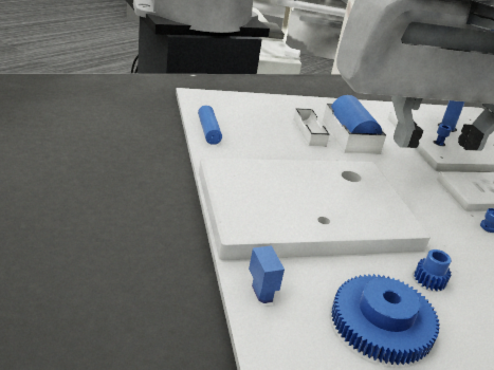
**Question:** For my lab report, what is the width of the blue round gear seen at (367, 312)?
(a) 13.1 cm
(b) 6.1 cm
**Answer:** b

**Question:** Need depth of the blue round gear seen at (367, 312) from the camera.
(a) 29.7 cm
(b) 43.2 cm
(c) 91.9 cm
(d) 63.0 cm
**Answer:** a

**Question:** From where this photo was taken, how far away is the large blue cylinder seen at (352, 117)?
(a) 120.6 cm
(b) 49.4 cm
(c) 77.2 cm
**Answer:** b

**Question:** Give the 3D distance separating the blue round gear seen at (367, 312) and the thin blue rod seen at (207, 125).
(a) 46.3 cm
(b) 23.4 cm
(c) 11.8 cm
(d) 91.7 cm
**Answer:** b

